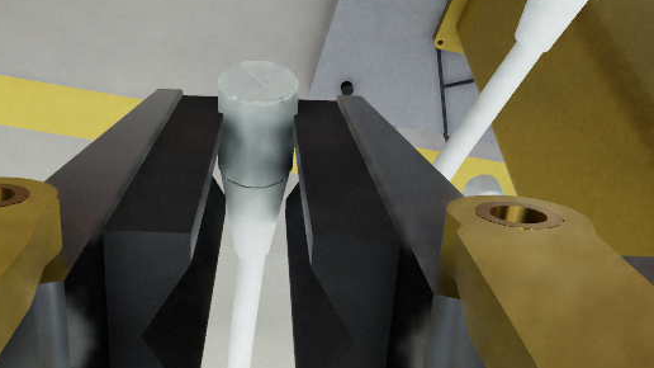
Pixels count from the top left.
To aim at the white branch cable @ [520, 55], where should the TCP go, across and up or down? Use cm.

4.4 cm to the right; 1.6 cm up

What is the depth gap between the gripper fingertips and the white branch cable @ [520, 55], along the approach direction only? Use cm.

0.7 cm

